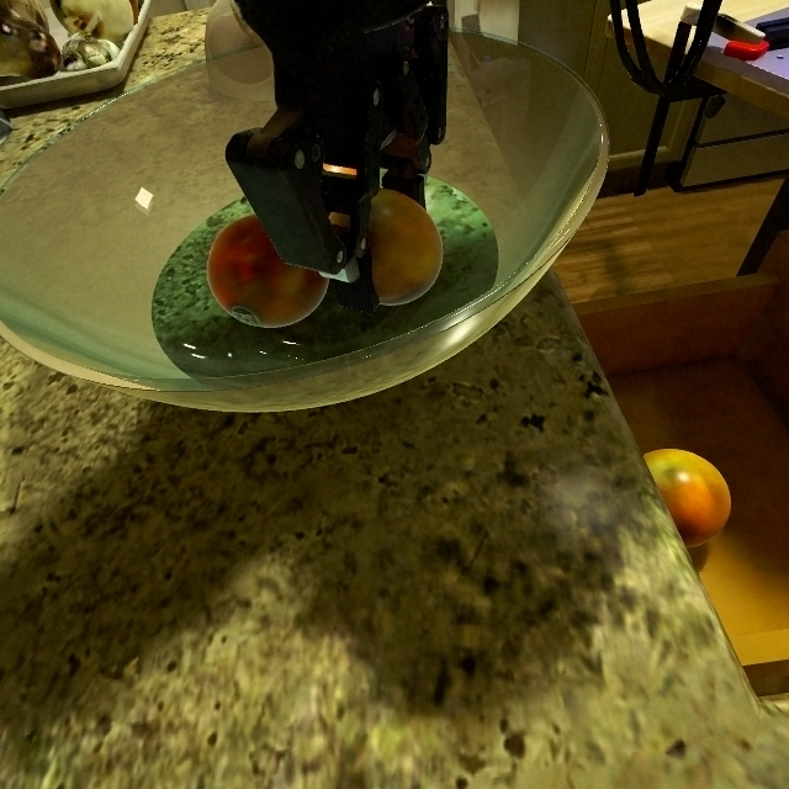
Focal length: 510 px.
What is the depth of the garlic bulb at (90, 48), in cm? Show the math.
True span ≈ 5.9 cm
Opposite edges: (61, 54), (113, 44)
Span in the image = √((113 - 61)² + (54 - 44)²) = 53 px
Depth = focal length × true span / span in the image = 510 × 5.9 / 53 = 56.8 cm
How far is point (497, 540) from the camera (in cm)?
21.9
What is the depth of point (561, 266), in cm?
165.1
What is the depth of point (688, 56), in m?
0.26
